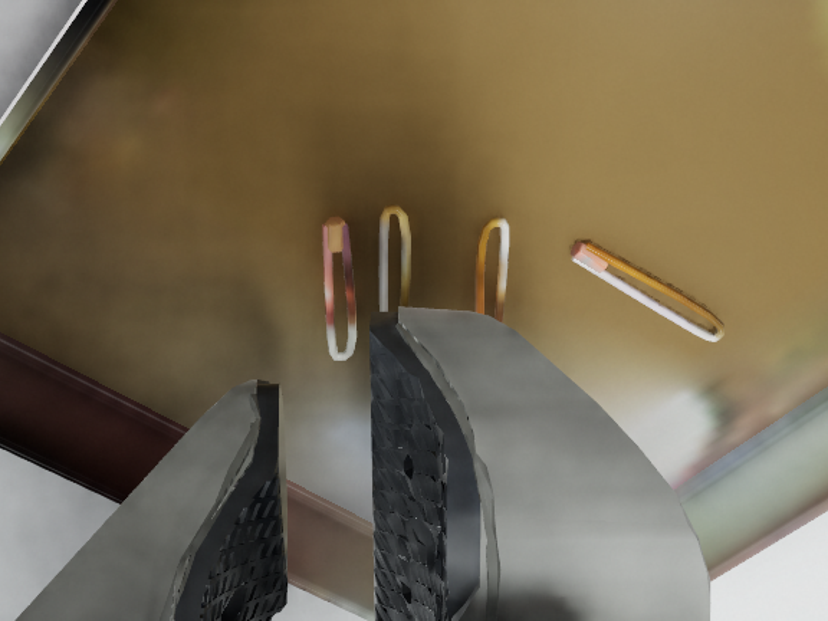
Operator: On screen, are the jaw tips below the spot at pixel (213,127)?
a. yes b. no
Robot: a. yes
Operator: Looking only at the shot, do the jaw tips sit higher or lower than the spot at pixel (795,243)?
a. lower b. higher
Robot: a. lower
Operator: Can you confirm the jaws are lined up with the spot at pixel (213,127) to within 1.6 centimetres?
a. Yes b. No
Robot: b. No
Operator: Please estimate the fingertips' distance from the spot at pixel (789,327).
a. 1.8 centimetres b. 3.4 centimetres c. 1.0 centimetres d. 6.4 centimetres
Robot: d. 6.4 centimetres
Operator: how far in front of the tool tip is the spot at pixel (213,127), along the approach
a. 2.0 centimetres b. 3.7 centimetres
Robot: a. 2.0 centimetres
